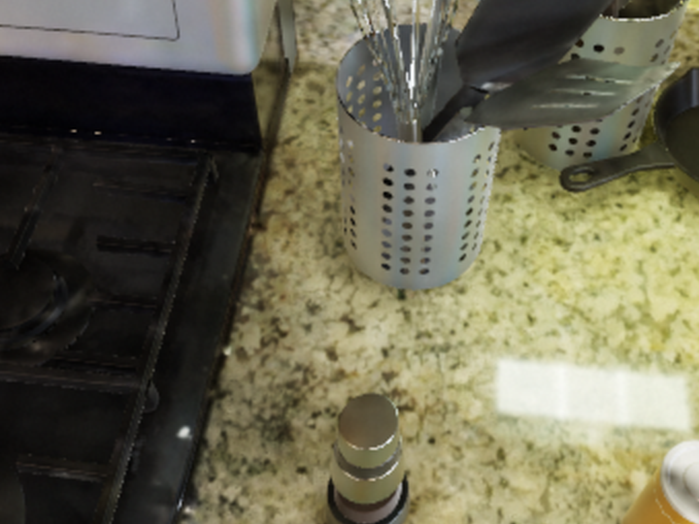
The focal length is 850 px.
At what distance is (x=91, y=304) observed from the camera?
2.111ft

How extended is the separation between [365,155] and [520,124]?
0.131 m

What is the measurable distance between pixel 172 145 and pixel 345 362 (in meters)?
0.265

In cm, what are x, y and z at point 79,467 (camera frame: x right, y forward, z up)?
(-17.5, 56.8, -13.2)

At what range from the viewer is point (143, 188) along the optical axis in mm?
698

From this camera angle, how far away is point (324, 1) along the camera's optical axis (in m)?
0.782

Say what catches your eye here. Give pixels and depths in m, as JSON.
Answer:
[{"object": "utensil holder", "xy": [378, 250], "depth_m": 0.660}]

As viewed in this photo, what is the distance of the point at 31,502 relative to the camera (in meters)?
0.605

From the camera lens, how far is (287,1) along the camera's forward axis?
0.815 metres

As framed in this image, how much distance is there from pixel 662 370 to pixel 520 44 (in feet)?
0.929

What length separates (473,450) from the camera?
61.8 cm

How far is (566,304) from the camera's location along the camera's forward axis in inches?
26.95

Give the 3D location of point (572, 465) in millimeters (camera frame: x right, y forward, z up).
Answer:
(158, 610, -143)

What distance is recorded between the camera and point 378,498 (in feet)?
1.702

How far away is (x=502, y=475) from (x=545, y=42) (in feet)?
0.984
